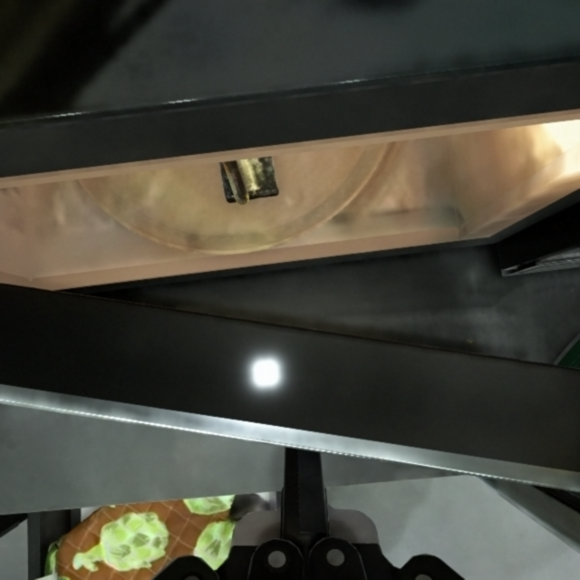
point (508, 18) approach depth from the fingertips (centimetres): 3.5
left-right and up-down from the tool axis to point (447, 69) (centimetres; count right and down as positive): (4.0, -11.4)
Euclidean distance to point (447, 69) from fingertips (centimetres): 12.4
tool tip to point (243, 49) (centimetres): 12.4
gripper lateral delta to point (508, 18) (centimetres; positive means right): 5.8
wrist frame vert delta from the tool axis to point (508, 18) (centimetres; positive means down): -12.7
